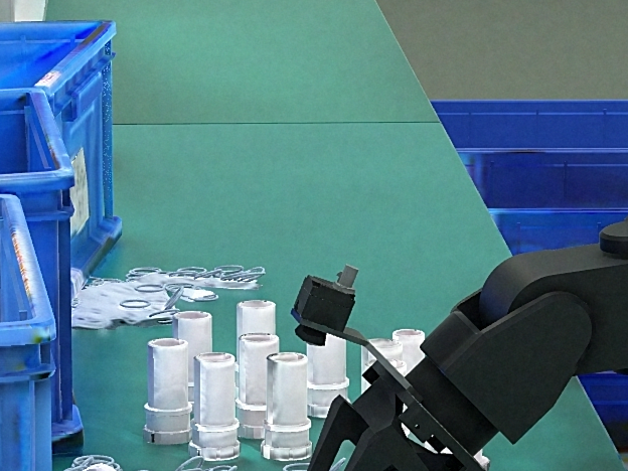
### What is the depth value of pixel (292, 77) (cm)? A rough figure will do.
360

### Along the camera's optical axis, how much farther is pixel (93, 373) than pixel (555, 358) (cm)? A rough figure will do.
52

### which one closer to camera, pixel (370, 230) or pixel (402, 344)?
pixel (402, 344)

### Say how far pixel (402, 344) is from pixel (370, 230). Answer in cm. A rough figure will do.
67

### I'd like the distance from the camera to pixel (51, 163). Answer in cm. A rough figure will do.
215

